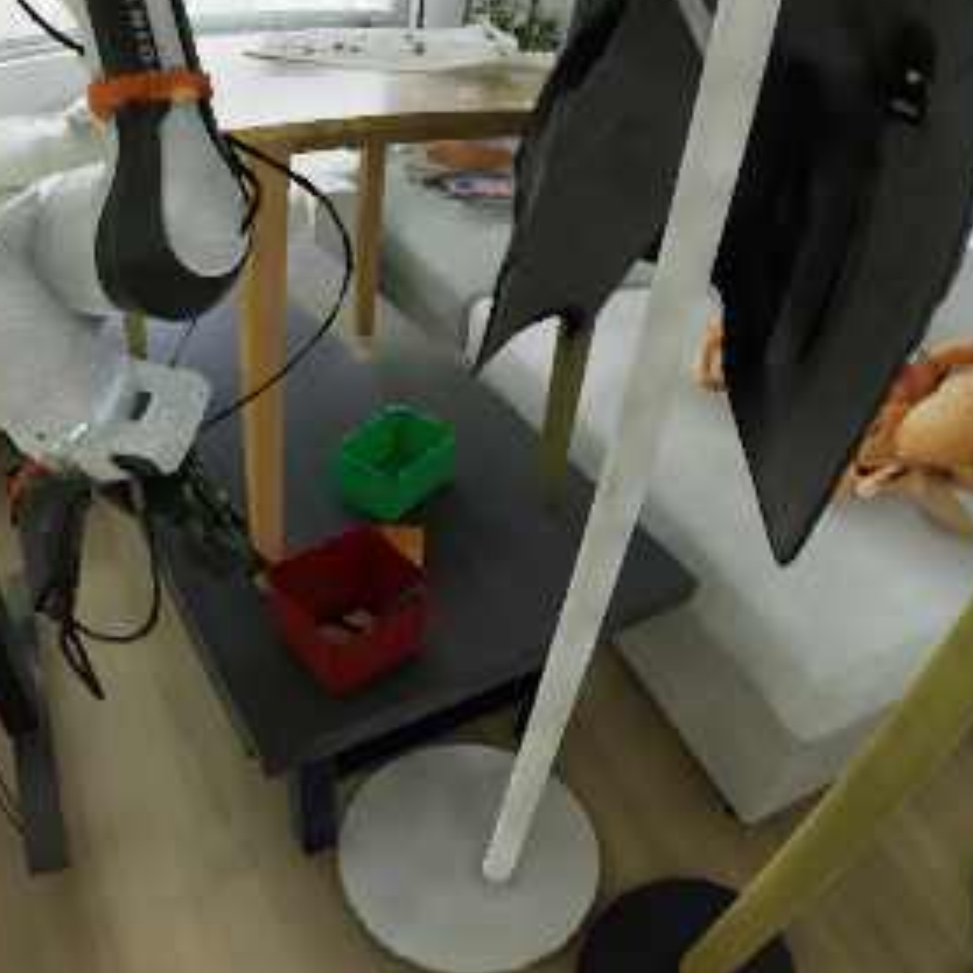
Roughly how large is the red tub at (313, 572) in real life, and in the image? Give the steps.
Actual span ≈ 16.6 cm
Opposite edges: (284, 640), (423, 570)
Span in pixels = √((423 - 284)² + (640 - 570)²) = 156 px
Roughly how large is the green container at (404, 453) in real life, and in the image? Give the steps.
Actual span ≈ 14.0 cm
Opposite edges: (345, 437), (440, 485)
Span in pixels = √((440 - 345)² + (485 - 437)²) = 106 px
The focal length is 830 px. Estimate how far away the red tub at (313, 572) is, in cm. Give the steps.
Depth = focal length × actual span / span in pixels = 830 × 16.6 / 156 = 88.3 cm
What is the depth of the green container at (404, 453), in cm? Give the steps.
Depth = focal length × actual span / span in pixels = 830 × 14.0 / 106 = 109.6 cm
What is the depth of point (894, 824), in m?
1.257
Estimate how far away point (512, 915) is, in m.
1.089
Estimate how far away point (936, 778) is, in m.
1.333
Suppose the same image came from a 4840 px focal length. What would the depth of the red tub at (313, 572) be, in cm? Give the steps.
Depth = focal length × actual span / span in pixels = 4840 × 16.6 / 156 = 515.0 cm
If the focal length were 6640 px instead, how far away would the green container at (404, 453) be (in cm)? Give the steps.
Depth = focal length × actual span / span in pixels = 6640 × 14.0 / 106 = 877.0 cm
